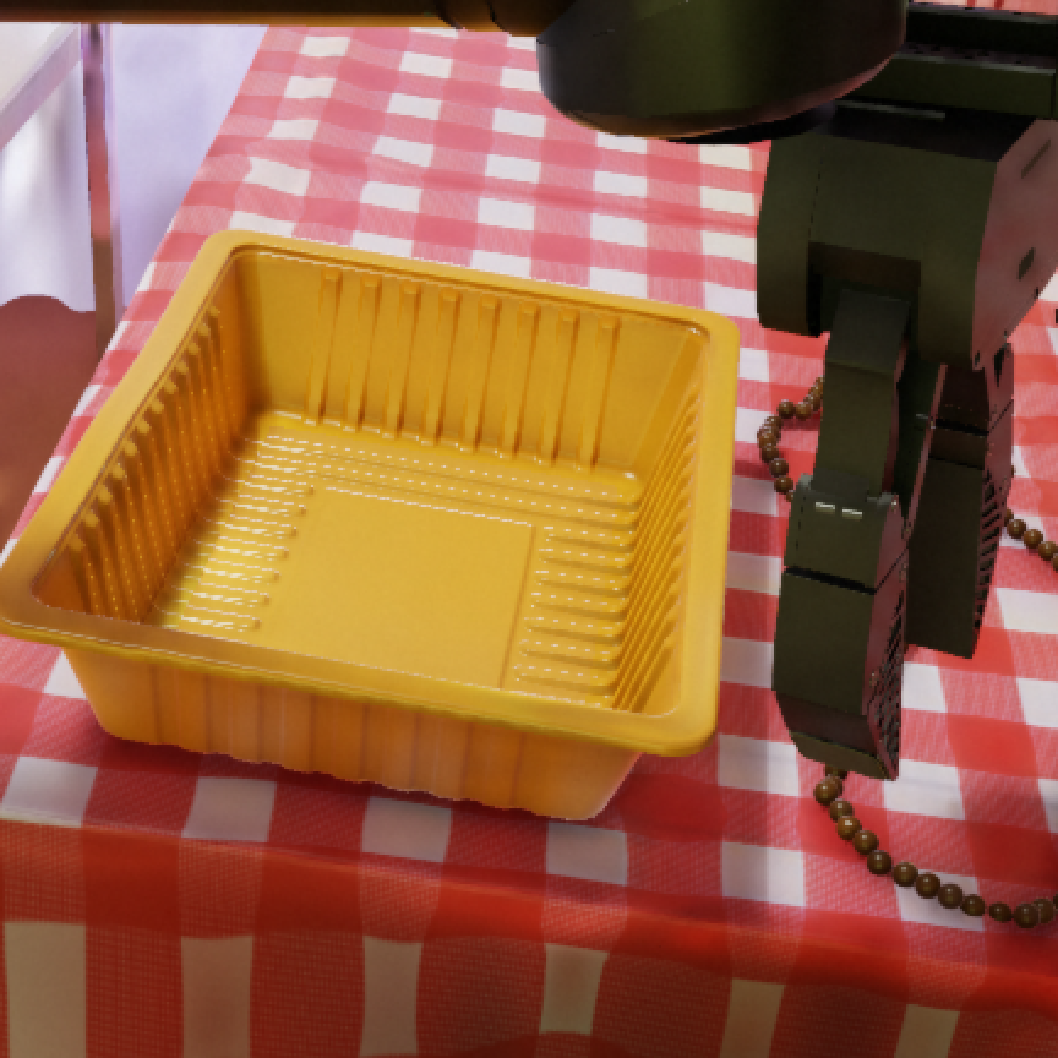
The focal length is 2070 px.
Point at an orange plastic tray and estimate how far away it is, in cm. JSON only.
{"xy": [422, 554], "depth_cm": 72.1}
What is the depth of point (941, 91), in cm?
48.0
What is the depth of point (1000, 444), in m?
0.582
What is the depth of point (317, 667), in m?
0.566
